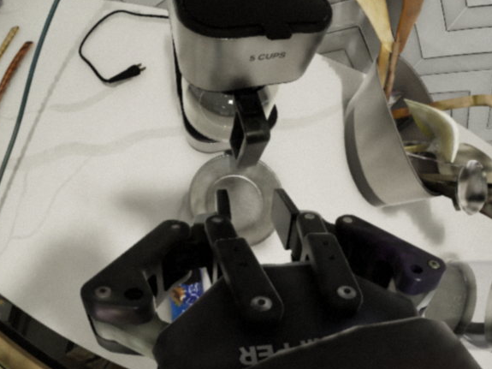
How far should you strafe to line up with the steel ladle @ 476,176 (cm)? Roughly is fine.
About 28cm right.
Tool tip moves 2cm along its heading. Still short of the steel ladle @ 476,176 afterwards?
Yes.
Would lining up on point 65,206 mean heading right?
No.
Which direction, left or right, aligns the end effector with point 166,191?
Easy: left.
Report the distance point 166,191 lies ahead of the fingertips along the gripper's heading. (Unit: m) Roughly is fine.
0.22m in the pointing direction.
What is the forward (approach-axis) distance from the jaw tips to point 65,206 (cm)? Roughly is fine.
20cm more.
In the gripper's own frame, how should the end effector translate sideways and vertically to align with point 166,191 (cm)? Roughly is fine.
Move 8cm left and 8cm down.
